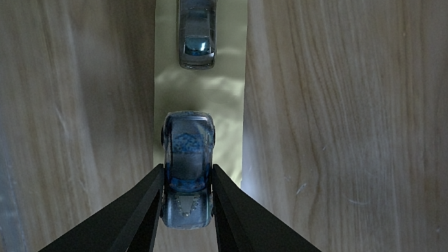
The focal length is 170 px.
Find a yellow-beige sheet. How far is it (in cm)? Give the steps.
Position in the image: (207, 94)
Edge pixels: (204, 96), (235, 97)
Size in the image = sqrt((235 - 204)^2 + (97 - 96)^2) = 31 px
Actual size: about 2.8 cm
Distance from the camera = focal length * actual size / size in the image = 170 * 2.8 / 31 = 15.4 cm
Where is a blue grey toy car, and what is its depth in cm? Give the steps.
Position in the image: (195, 131)
Edge pixels: (186, 229), (188, 110)
Size in the image = sqrt((188 - 186)^2 + (229 - 110)^2) = 119 px
Actual size: about 7.4 cm
Distance from the camera = focal length * actual size / size in the image = 170 * 7.4 / 119 = 10.6 cm
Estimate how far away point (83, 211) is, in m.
0.163
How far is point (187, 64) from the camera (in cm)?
14.0
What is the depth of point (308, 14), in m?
0.159
